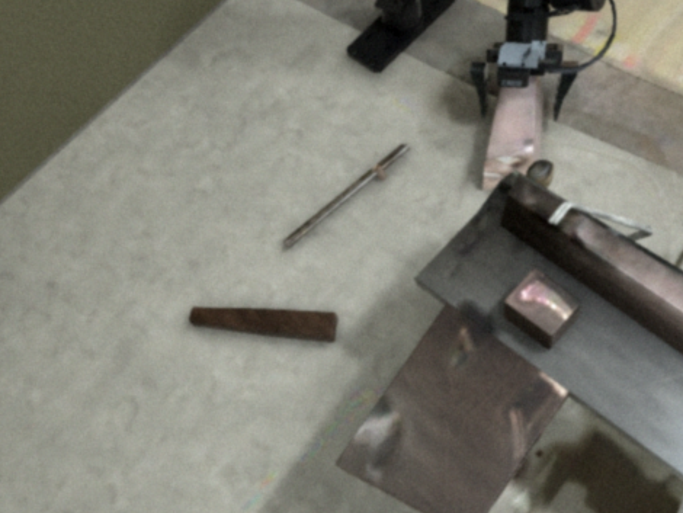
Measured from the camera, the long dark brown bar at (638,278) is 33.1 in away.
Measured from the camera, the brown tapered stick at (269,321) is 46.4 in away.
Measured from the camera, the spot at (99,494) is 44.6 in away.
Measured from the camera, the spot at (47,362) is 48.6 in away.
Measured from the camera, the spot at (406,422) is 34.3 in away.
